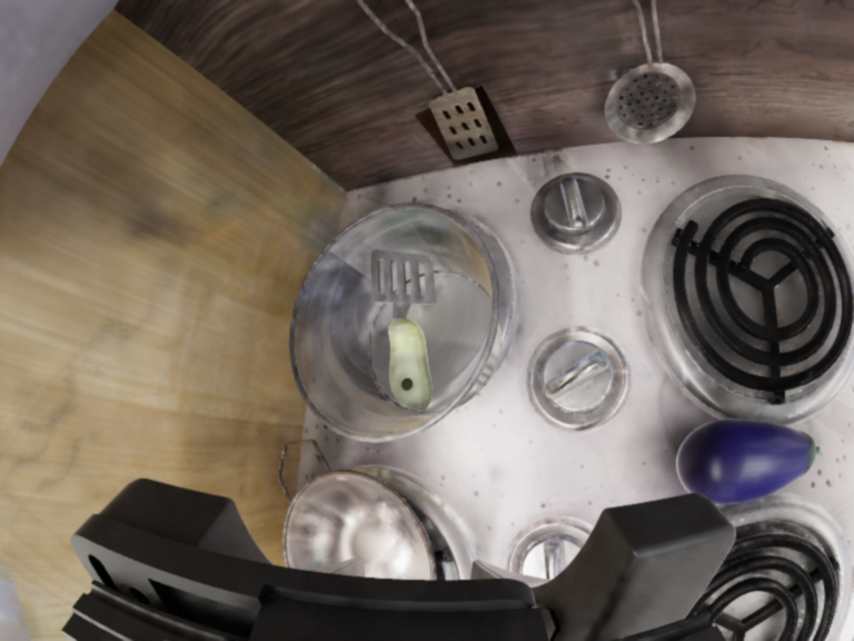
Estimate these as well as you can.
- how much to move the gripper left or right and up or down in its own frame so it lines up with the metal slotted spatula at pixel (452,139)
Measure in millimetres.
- The gripper should go 18 millimetres to the right and 182 millimetres up.
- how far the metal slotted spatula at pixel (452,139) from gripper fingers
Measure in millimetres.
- About 221 millimetres.
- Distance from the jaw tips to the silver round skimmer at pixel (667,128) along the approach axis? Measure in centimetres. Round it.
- It's 8 centimetres.
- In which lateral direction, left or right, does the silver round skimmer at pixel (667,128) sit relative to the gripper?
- I'm going with right.
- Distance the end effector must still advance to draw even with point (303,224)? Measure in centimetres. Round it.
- About 16 centimetres, forward only.
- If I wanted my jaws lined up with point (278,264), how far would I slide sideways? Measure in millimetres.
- That's 94 millimetres to the left.
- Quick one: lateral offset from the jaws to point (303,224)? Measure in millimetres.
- 84 millimetres to the left, approximately.
